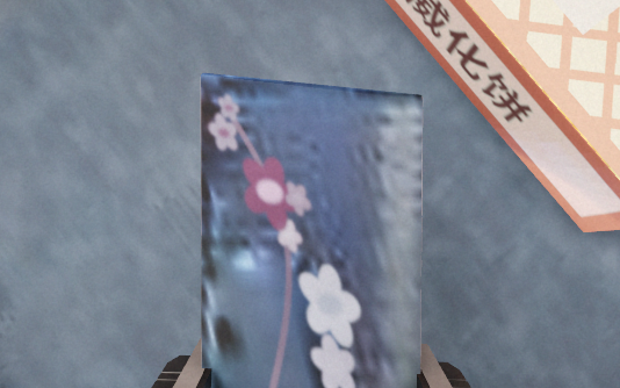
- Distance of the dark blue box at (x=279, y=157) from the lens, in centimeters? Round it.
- Estimated at 13 centimeters.
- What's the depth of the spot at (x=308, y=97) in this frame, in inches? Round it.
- It's 5 inches away.
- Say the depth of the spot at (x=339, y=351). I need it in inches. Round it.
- That's 5 inches.
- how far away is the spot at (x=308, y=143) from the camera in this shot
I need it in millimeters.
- Approximately 132 millimeters.
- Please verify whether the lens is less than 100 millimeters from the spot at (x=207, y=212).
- no
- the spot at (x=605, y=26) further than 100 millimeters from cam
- yes
